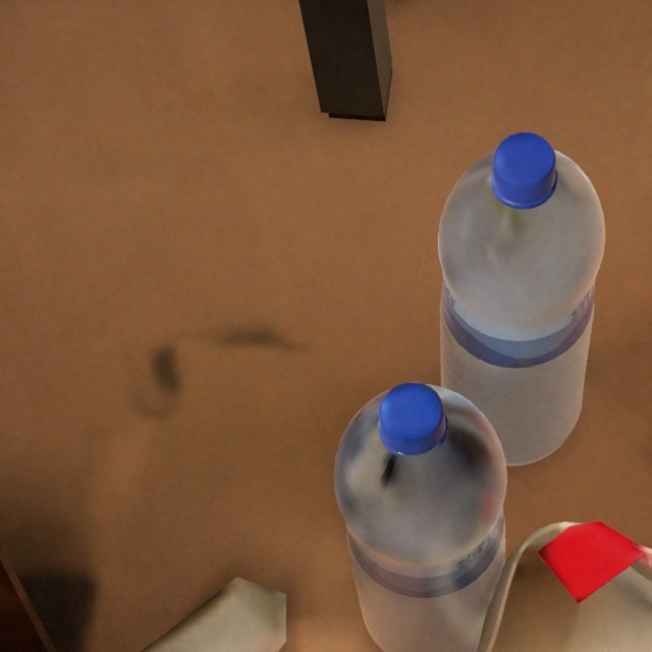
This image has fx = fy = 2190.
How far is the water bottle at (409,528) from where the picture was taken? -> 1045 mm
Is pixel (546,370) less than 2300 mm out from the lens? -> yep
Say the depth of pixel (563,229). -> 1080 mm
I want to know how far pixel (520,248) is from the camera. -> 1080 mm
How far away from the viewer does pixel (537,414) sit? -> 1251 mm
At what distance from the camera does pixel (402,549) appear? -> 1062 mm
